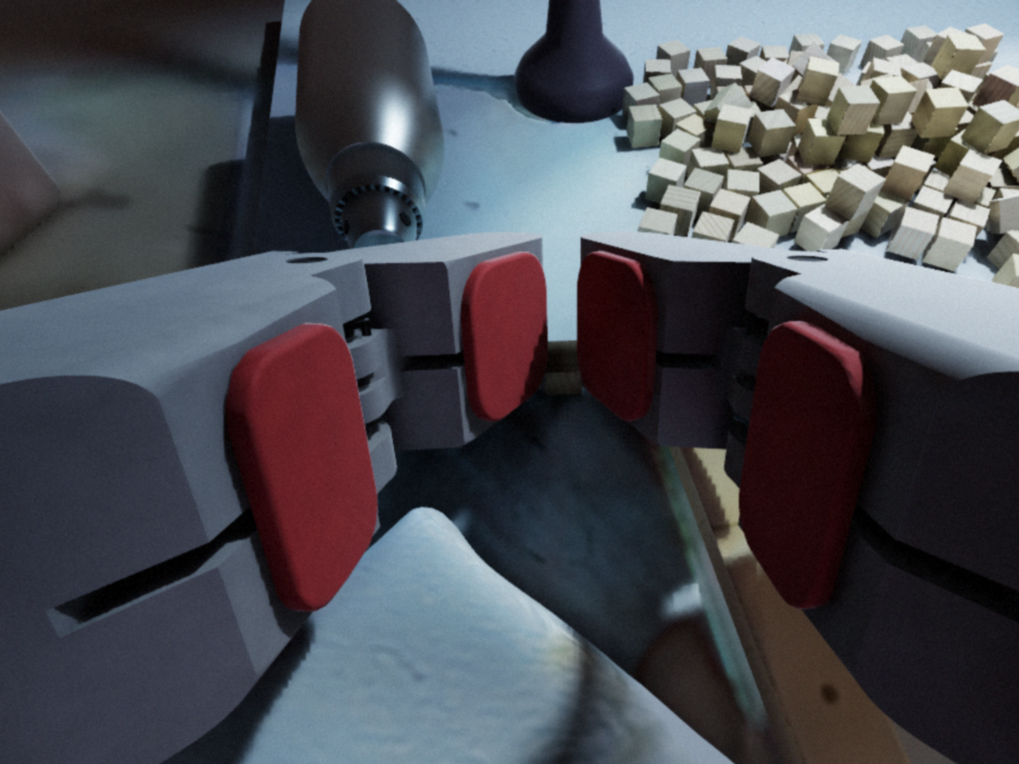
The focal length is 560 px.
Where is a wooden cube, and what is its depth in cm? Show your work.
Location: (980, 130)
Edges: (974, 113), (1011, 139)
Size in pixels = √((1011 − 974)² + (139 − 113)²) = 45 px
True size ≈ 1.4 cm
Depth = focal length × true size ÷ size in pixels = 560 × 1.4 ÷ 45 = 17.4 cm
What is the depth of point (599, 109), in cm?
21.4
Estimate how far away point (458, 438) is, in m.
0.105
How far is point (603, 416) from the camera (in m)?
0.145
